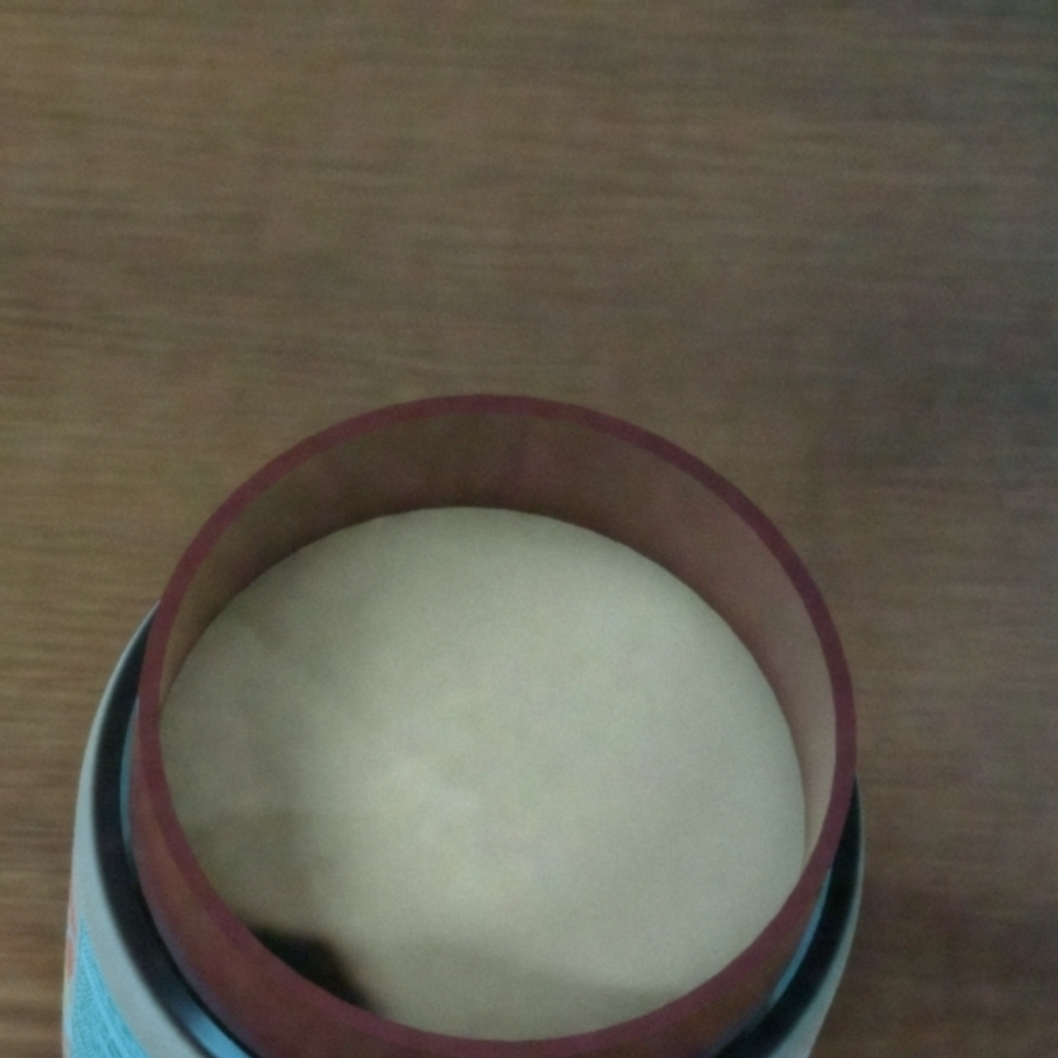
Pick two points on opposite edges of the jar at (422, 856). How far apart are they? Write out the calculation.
Physical size ≈ 6.6 cm
Edges: (72, 856), (863, 856)
Size in the image = 863 - 72 = 791 px
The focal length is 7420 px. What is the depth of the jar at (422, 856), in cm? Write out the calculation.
Distance = focal length · physical size / size in the image = 7420 · 6.6 / 791 = 61.9 cm
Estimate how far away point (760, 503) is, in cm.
70.8
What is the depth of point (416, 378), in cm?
71.2
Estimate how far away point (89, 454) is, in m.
0.71
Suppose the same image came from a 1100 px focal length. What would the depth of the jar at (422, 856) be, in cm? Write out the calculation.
Distance = focal length · physical size / size in the image = 1100 · 6.6 / 791 = 9.2 cm
